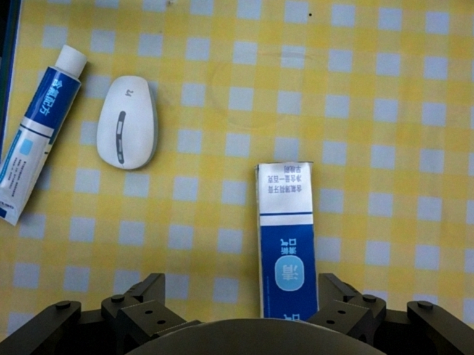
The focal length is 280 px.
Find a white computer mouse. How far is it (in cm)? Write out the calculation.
Location: (121, 116)
Edge pixels: (127, 75), (127, 169)
Apparent size = 169 − 75 = 94 px
Real size ≈ 10.1 cm
Distance from the camera = focal length × real size ÷ apparent size = 280 × 10.1 ÷ 94 = 30.1 cm
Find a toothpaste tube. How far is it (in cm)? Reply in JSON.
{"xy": [24, 163], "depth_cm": 29.1}
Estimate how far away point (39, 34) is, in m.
0.33
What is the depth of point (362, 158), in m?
0.32
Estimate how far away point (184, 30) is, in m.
0.33
